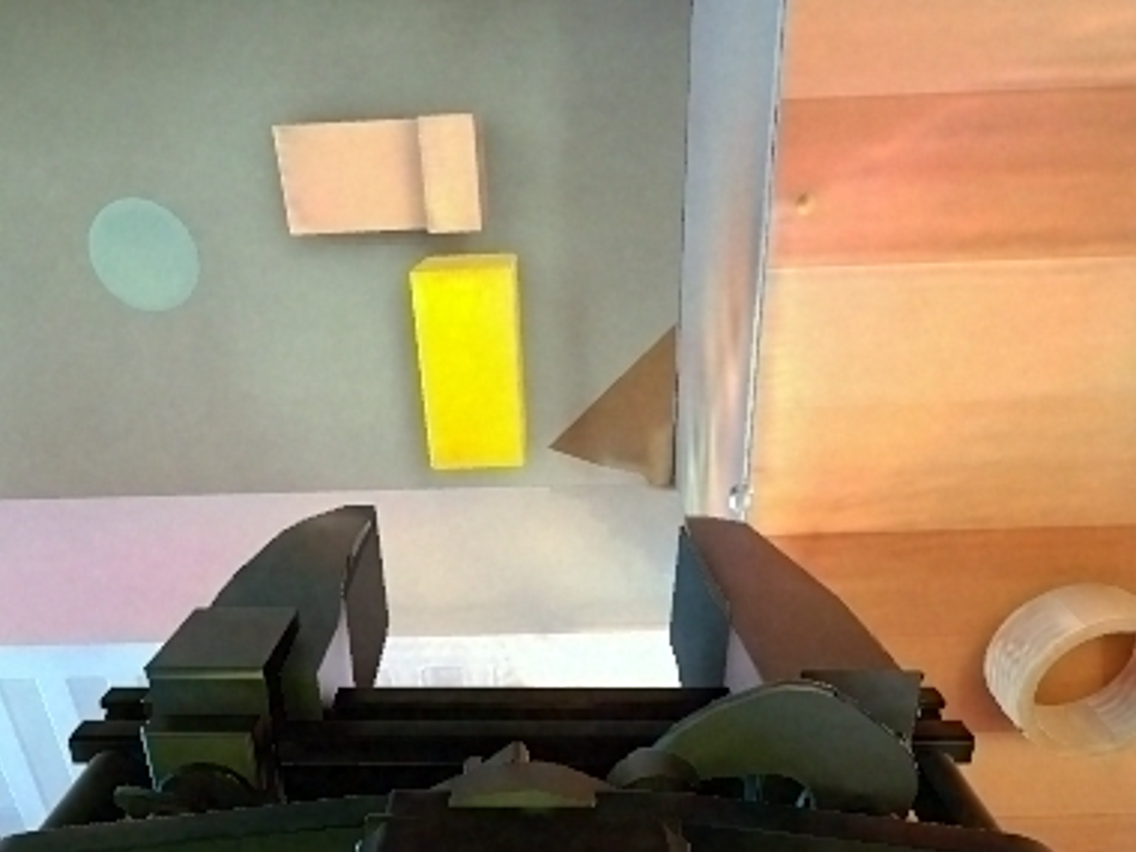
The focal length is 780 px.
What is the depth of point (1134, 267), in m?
0.15
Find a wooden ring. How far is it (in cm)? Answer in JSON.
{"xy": [1023, 659], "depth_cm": 17.9}
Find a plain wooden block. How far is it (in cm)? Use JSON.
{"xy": [360, 177], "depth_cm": 22.0}
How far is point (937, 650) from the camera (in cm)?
19.3
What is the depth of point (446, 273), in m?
0.22
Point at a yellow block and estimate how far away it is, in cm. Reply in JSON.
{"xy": [488, 348], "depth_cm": 22.5}
